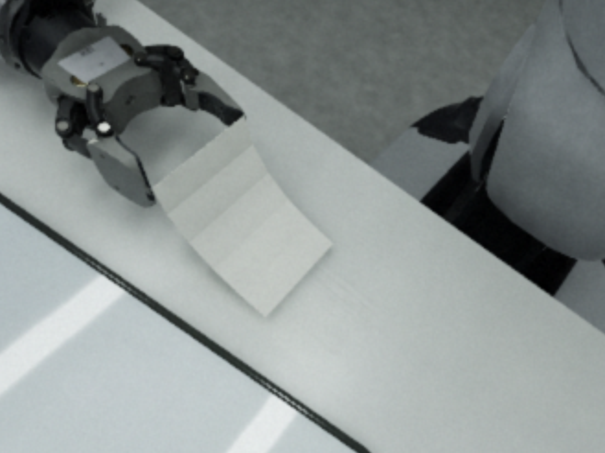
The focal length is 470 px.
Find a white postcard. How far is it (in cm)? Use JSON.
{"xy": [251, 240], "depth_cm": 39.9}
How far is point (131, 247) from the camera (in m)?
0.40
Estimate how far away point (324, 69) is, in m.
1.50
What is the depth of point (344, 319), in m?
0.41
